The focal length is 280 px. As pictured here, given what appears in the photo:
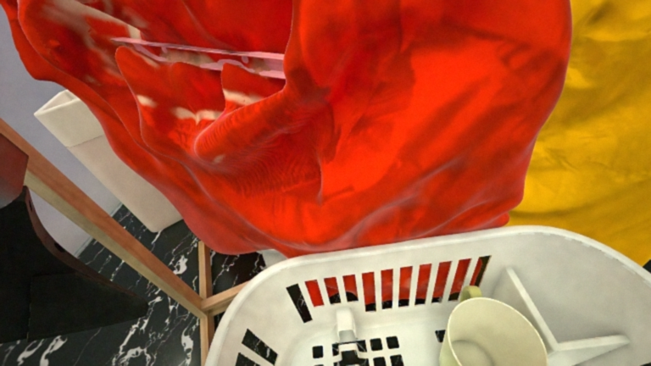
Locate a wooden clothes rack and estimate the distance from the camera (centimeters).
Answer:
[147,264], 30.7 centimeters

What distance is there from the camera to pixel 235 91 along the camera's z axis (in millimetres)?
183

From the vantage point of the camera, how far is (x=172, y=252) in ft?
1.755

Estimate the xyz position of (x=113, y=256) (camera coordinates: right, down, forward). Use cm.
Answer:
(-42.1, 14.5, 54.8)

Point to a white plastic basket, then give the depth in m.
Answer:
[567,277], 0.301 m

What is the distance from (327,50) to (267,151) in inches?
4.11

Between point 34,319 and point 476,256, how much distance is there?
0.375 metres

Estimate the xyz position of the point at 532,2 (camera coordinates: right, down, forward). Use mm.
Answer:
(84, -73, 112)

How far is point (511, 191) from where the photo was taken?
21.2 cm

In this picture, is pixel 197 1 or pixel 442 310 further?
pixel 442 310

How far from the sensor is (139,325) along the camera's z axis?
1.453 feet

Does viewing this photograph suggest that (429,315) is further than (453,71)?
Yes

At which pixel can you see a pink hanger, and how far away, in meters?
(276, 69), 0.197 meters

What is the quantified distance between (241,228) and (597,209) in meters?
0.454

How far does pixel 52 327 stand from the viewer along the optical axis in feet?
0.581

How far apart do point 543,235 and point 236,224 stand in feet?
1.084

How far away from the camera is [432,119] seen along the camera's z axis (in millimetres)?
143

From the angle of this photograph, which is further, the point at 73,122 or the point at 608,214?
the point at 73,122

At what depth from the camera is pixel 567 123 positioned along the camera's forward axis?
1.100 ft

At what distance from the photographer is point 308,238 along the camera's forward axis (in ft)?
0.724
